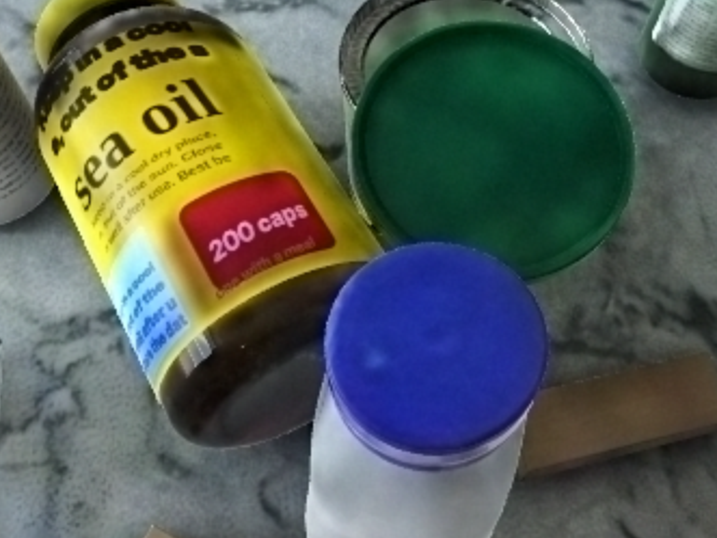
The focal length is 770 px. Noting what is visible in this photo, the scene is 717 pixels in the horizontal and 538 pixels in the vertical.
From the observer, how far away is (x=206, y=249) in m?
0.206

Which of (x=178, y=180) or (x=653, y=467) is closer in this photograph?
(x=178, y=180)

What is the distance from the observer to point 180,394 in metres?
0.204

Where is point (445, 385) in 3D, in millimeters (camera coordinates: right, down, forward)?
(15, 20, 128)

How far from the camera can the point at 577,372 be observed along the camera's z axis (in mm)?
270

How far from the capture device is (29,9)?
0.357m

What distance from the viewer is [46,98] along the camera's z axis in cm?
24.7

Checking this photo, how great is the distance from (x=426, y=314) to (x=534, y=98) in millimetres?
129

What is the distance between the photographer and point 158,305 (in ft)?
0.686

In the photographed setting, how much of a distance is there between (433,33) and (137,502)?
179 millimetres

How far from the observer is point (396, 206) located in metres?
0.227

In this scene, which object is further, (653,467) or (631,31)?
(631,31)

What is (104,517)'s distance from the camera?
9.89 inches

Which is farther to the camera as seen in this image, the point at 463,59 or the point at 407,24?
the point at 407,24

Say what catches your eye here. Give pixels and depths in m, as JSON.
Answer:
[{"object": "wooden block", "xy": [651, 389], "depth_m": 0.251}, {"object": "green lid", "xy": [521, 184], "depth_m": 0.229}]

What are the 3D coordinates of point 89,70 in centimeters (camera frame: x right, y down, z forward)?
(-8.0, -5.9, 23.7)

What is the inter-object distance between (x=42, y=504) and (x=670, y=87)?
29.1cm

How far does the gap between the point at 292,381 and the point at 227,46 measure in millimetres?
110
